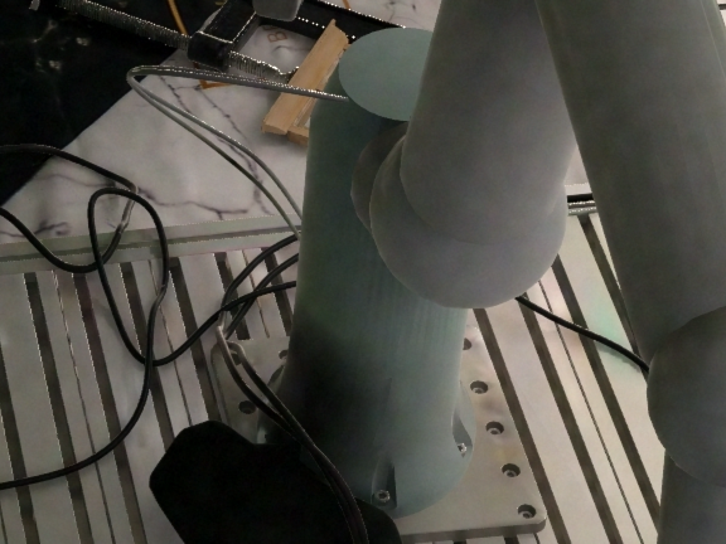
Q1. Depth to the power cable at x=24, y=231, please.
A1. Approximately 2.36 m

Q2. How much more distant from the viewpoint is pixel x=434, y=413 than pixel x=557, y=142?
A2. Approximately 0.36 m

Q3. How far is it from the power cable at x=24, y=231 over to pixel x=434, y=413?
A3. Approximately 0.41 m

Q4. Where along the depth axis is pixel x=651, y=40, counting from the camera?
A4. Approximately 1.51 m

